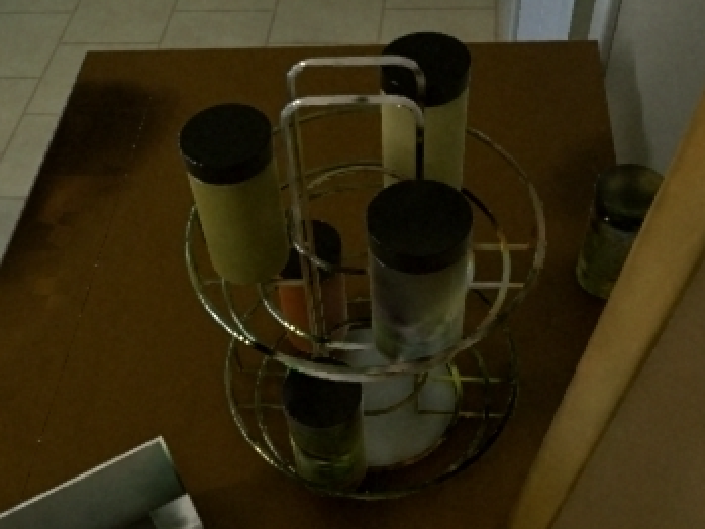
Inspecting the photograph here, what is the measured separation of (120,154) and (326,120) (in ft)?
0.59

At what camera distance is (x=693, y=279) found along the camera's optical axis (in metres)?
0.27

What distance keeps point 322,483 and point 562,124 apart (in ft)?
1.25

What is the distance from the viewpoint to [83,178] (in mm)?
721

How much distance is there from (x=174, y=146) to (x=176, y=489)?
331mm

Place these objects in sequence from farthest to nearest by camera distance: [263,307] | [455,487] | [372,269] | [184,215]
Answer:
1. [184,215]
2. [263,307]
3. [455,487]
4. [372,269]

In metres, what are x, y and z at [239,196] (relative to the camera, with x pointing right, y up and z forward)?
(-0.053, 0.031, 0.404)

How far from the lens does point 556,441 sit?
1.341 ft

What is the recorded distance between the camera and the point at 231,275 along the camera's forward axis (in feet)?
1.47

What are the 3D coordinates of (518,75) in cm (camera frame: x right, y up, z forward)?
(14.0, 16.2, 77.3)

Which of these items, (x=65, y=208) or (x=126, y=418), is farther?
(x=65, y=208)

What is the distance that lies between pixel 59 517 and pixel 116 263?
0.23 m

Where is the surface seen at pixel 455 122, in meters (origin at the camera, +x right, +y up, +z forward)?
(0.050, 0.070, 0.438)

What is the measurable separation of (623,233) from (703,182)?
1.005 ft

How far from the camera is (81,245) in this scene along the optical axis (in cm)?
67.2

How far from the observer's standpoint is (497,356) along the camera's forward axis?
1.929 ft

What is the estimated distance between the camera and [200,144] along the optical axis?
1.304ft

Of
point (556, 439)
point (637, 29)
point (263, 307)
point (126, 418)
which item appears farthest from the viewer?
point (637, 29)

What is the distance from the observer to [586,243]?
0.59 metres

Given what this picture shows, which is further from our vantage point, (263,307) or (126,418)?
(263,307)

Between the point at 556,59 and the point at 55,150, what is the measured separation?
1.454 ft

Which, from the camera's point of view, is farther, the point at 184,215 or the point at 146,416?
the point at 184,215

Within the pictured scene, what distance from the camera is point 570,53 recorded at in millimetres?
788
